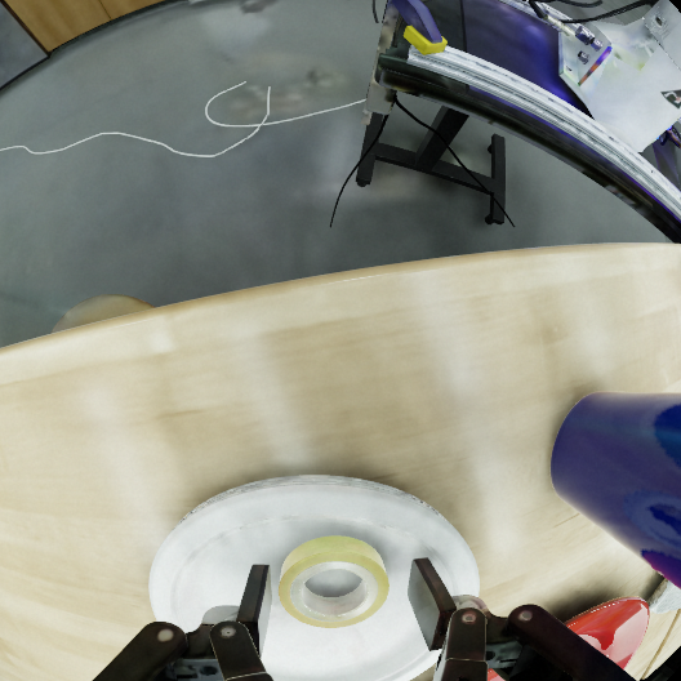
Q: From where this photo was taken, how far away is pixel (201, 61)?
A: About 106.3 centimetres.
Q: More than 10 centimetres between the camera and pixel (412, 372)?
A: Yes.
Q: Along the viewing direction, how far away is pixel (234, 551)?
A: About 12.1 centimetres.
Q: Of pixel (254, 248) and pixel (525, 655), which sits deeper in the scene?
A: Pixel (254, 248).
